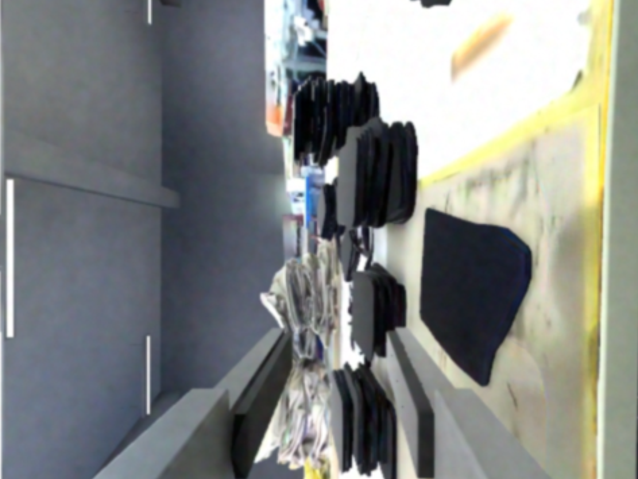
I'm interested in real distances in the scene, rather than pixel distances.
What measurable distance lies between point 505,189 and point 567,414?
15.2 centimetres

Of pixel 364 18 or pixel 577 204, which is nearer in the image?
pixel 577 204

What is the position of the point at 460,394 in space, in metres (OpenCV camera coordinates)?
(0.024, 0.026, 0.049)

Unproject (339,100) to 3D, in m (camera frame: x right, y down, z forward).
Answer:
(0.039, -0.251, 0.544)

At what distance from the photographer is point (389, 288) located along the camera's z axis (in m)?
0.414

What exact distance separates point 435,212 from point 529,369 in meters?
0.176

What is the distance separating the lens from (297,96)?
0.523 m

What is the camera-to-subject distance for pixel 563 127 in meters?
0.170

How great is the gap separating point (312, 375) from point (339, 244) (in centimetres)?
45.9

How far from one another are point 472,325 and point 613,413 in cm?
11.0

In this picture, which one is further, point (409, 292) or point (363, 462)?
point (363, 462)

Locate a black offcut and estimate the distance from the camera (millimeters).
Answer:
(453, 284), 284 millimeters

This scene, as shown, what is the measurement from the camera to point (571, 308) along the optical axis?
0.163 metres

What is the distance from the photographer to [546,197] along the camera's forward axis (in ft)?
0.593

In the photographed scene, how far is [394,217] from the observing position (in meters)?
0.423

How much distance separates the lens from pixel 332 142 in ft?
1.906

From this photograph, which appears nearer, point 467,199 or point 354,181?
point 467,199

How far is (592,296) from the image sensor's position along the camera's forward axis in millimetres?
151
